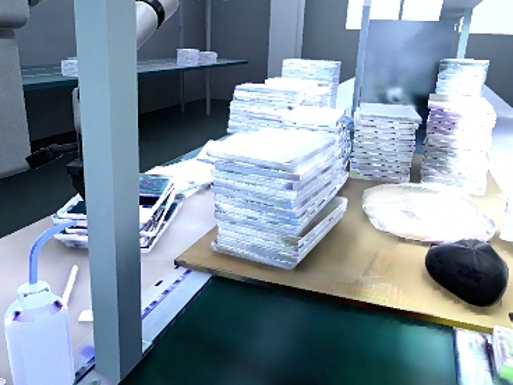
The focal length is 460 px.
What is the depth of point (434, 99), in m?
1.265
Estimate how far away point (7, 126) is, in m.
0.887
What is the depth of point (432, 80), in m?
1.962
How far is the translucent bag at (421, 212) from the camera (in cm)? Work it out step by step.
Actual span ≈ 25.6 cm
Endpoints: (362, 208), (490, 218)
Apparent span = √((490 - 362)² + (218 - 208)²) = 128 px
Distance from the camera = focal length × actual span / apparent span = 460 × 25.6 / 128 = 92.0 cm
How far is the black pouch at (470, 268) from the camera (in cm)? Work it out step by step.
Actual span ≈ 12.4 cm
Endpoints: (436, 245), (504, 291)
Apparent span = √((504 - 436)² + (291 - 245)²) = 82 px
Distance from the camera = focal length × actual span / apparent span = 460 × 12.4 / 82 = 69.6 cm
